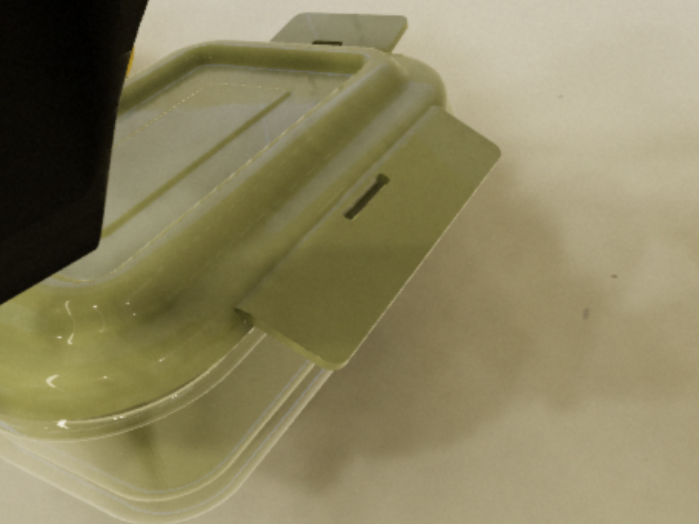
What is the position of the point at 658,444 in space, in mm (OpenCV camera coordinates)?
(66, 39, 158)

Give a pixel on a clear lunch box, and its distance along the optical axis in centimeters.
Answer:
(129, 470), 13.7 centimeters

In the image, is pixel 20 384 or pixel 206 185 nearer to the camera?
pixel 20 384

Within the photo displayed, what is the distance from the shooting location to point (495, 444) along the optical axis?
0.537 ft

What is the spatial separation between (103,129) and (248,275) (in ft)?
0.141

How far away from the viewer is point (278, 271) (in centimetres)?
13.2

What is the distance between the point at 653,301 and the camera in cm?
19.5

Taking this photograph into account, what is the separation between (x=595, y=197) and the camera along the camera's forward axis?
24.0 cm

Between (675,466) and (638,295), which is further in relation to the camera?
(638,295)

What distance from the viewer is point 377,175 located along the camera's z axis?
15.6 cm

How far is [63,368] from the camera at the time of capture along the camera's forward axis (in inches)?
4.55

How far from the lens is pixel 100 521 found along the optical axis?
0.162 m

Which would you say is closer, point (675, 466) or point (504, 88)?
point (675, 466)

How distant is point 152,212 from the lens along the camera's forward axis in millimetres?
149

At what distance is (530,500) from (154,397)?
81mm

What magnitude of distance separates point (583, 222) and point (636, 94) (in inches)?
3.74

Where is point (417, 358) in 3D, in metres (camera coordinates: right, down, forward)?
(0.017, 0.025, 0.190)

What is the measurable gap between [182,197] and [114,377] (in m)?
0.049
